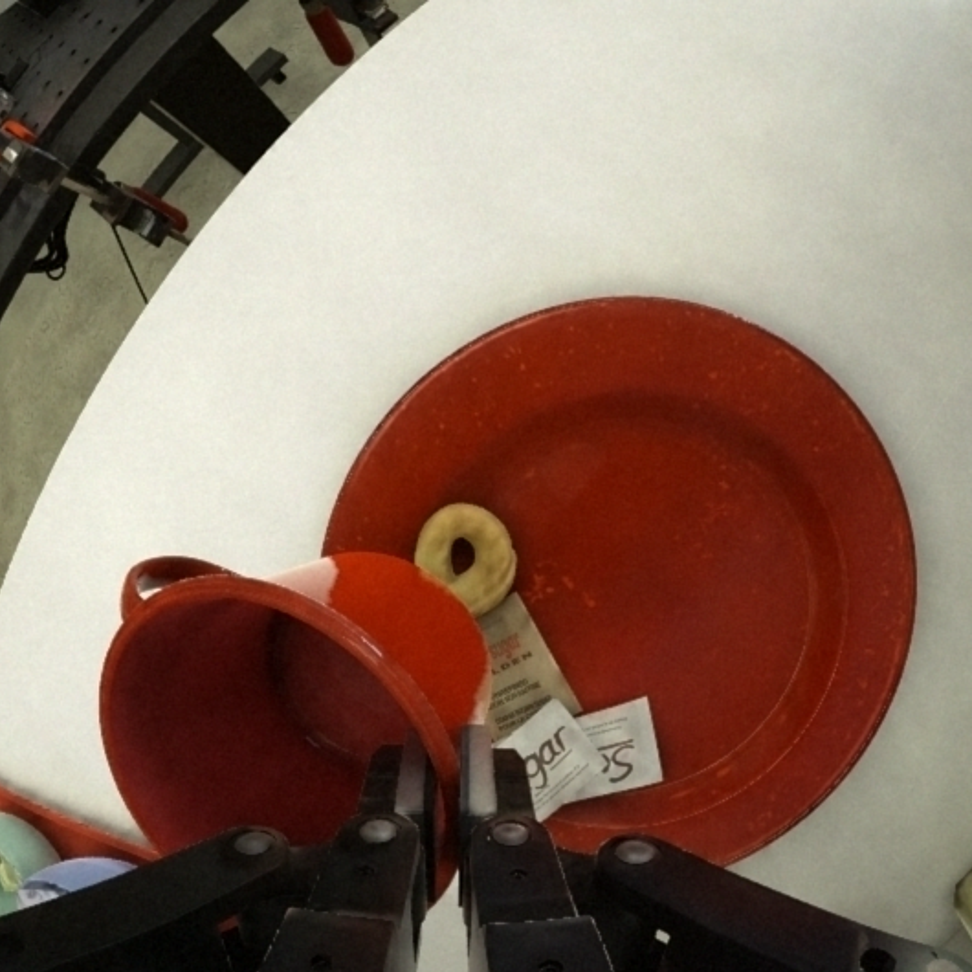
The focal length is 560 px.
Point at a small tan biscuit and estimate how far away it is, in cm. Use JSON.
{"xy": [494, 562], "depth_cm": 21.4}
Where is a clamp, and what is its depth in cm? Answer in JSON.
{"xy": [107, 198], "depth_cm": 25.1}
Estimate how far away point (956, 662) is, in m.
0.197
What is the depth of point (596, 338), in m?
0.197
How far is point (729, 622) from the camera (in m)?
0.216
